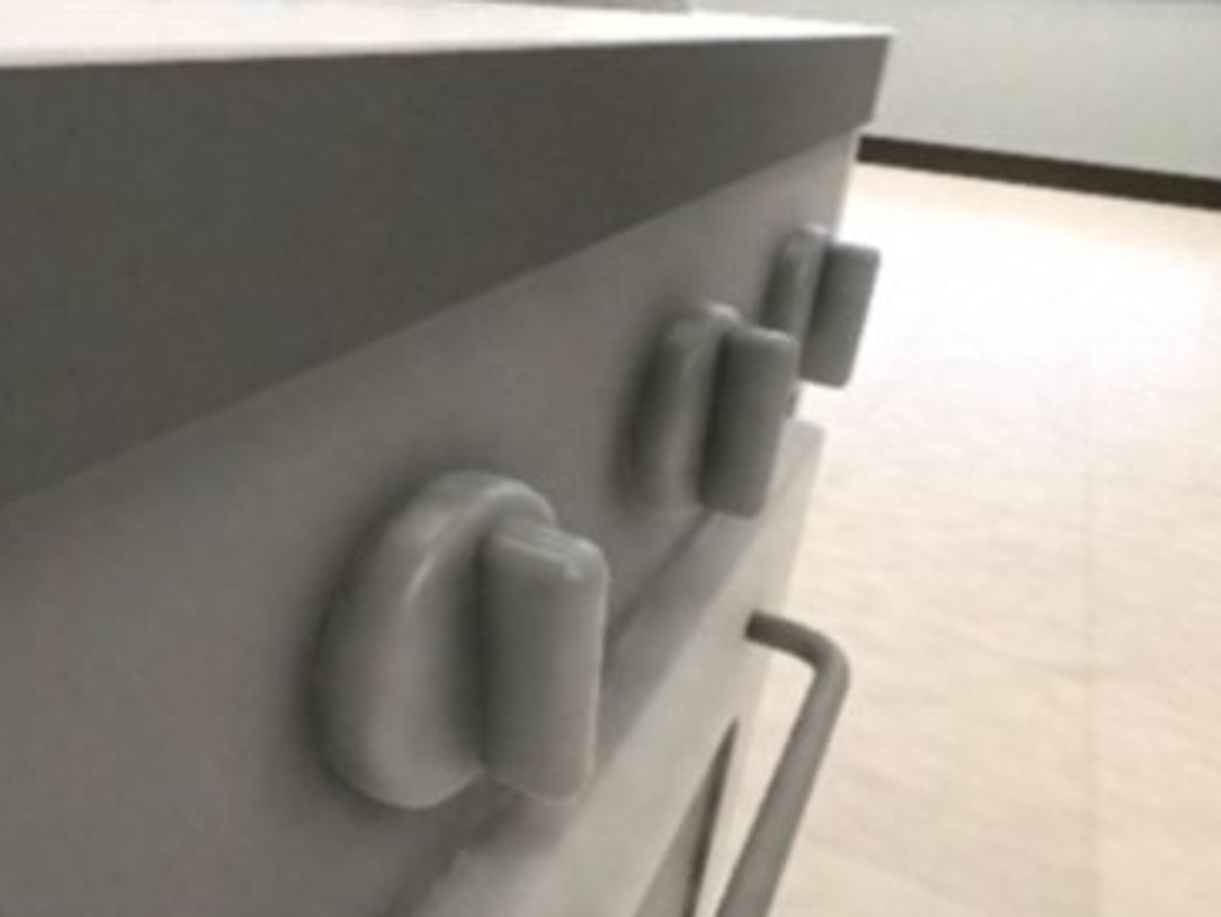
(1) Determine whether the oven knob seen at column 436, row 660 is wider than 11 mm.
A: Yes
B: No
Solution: A
